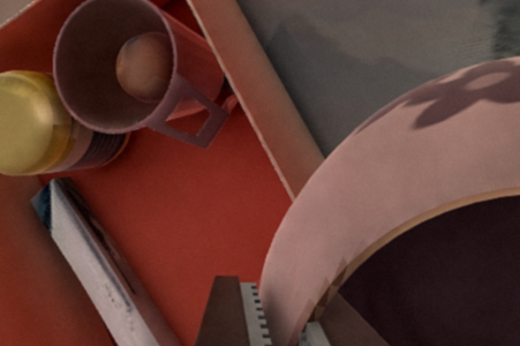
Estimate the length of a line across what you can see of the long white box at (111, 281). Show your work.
Physical span ~ 3.3 cm
Endpoints: (89, 296), (131, 269)
Apparent span = sqrt((131 - 89)**2 + (296 - 269)**2) = 50 px
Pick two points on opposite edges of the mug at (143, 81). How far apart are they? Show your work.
Physical span ~ 10.4 cm
Endpoints: (62, 27), (218, 131)
Apparent span = sqrt((218 - 62)**2 + (131 - 27)**2) = 187 px
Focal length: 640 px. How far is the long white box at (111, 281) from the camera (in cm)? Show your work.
Distance from the camera = focal length * physical span / apparent span = 640 * 3.3 / 50 = 42.2 cm
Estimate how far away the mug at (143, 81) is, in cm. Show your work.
Distance from the camera = focal length * physical span / apparent span = 640 * 10.4 / 187 = 35.6 cm
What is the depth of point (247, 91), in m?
0.321
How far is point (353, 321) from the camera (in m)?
0.097
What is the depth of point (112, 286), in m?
0.429
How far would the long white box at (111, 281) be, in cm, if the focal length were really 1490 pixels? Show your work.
Distance from the camera = focal length * physical span / apparent span = 1490 * 3.3 / 50 = 98.3 cm
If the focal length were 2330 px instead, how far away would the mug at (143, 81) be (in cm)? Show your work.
Distance from the camera = focal length * physical span / apparent span = 2330 * 10.4 / 187 = 129.6 cm
